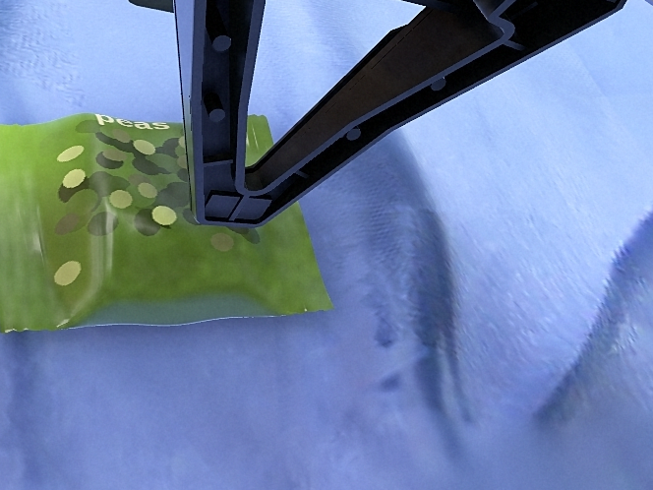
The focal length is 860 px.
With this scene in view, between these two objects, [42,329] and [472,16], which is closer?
[472,16]

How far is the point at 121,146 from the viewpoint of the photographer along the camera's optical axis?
0.202 m

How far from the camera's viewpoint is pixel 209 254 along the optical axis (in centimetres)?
19.0

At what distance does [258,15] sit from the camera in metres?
0.116

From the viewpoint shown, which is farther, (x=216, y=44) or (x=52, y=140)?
(x=52, y=140)

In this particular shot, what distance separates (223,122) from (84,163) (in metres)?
0.059

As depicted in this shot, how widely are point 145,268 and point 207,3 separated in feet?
0.240

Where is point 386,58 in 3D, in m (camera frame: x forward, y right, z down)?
(0.146, 0.010, -0.032)

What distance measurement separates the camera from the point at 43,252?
0.187m

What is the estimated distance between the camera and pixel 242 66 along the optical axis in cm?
12.8

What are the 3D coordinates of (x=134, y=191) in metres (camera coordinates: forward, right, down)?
(0.192, -0.042, -0.012)

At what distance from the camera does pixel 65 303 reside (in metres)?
0.179

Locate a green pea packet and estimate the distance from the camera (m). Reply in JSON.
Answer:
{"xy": [105, 195], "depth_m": 0.190}

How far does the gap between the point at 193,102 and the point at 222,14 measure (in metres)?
0.014

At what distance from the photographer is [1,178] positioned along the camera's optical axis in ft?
0.644

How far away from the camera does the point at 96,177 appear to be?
0.192 m

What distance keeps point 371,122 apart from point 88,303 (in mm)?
70

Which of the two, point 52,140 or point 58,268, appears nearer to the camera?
point 58,268
